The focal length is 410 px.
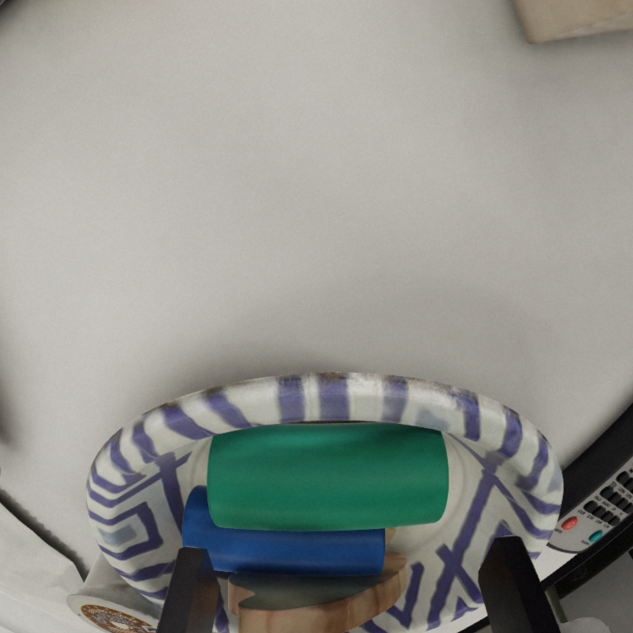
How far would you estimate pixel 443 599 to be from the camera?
135 millimetres

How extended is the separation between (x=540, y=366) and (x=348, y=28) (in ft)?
0.385

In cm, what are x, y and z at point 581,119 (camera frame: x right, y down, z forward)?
(7.5, -5.3, 9.0)

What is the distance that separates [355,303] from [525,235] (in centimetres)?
5.2

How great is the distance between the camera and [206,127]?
0.304 feet

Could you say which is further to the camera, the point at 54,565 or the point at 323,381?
the point at 54,565

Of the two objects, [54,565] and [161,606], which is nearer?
[161,606]

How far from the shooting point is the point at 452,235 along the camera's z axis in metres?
0.105

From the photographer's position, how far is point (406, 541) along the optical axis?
155 mm

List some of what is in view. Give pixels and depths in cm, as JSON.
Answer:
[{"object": "remote control", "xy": [626, 463], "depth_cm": 12.0}, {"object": "green block", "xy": [243, 484], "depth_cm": 9.5}]

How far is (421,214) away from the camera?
10.2 centimetres

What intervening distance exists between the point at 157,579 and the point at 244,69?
0.547ft

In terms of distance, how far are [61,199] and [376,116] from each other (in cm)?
9.0

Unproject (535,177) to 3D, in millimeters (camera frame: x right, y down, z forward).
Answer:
(61, -37, 98)

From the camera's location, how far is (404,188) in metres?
0.100

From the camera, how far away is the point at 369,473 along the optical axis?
0.314ft

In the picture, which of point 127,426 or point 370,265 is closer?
point 127,426

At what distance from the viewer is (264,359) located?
121 mm
